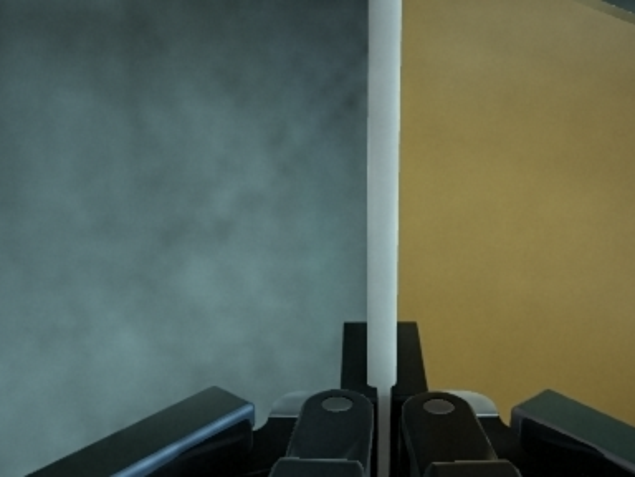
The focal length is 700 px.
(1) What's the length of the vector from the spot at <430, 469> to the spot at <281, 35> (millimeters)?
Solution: about 206 millimeters
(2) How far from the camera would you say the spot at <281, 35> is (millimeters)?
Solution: about 264 millimeters
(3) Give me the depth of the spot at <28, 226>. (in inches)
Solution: about 11.7 inches
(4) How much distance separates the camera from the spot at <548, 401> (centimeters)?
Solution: about 11.0 centimeters
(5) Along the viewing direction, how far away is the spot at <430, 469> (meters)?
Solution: about 0.089 meters
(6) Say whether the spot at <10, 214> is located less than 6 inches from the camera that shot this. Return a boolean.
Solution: false
